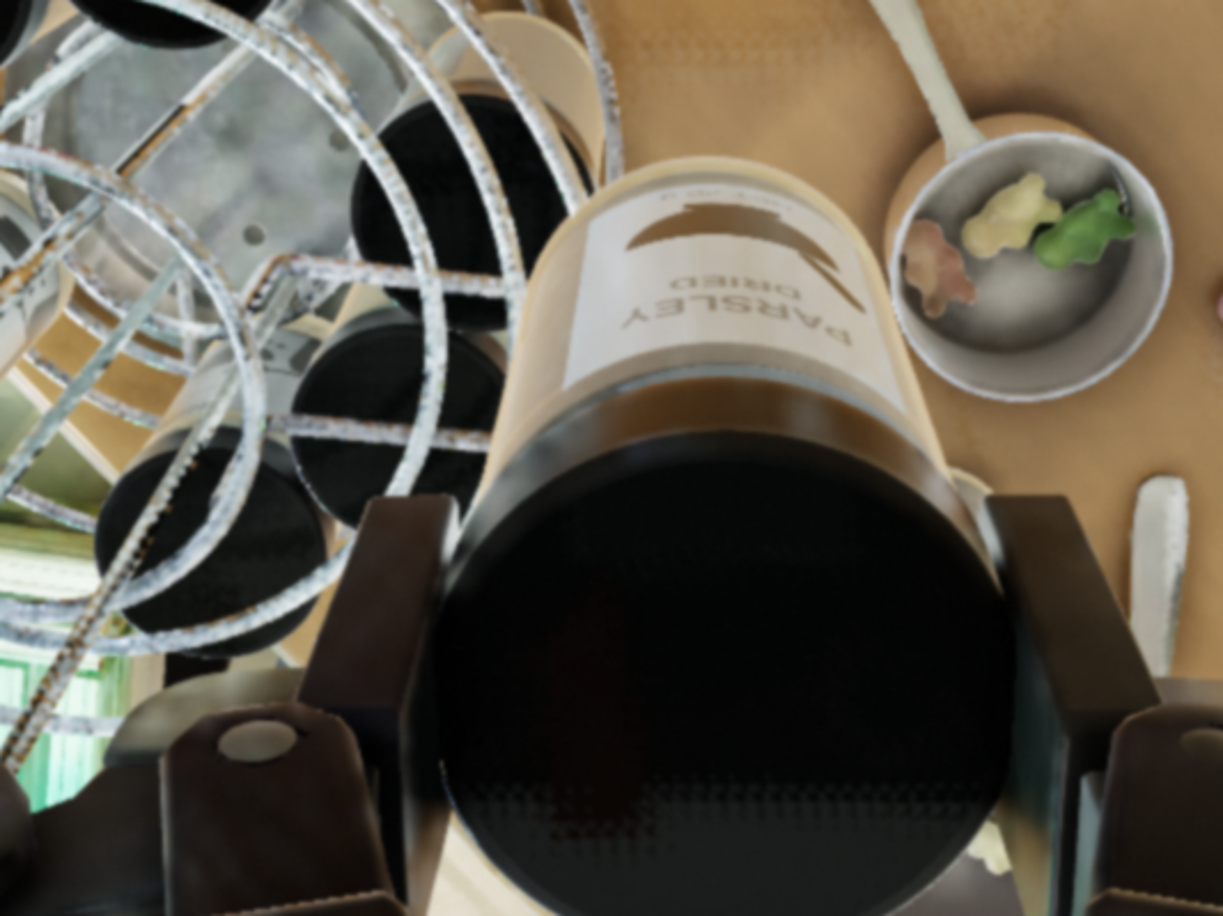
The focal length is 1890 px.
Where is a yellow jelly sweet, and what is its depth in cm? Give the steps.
Location: (1017, 226)
Endpoints: (968, 251), (1043, 194)
Size in pixels = √((1043 - 968)² + (251 - 194)²) = 94 px
Actual size ≈ 2.2 cm
Depth = focal length · actual size / size in pixels = 1890 · 2.2 / 94 = 44.2 cm
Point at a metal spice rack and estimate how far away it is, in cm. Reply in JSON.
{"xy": [216, 200], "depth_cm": 43.6}
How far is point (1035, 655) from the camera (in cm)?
13.1
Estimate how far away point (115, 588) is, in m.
0.282
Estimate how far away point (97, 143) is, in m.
0.432
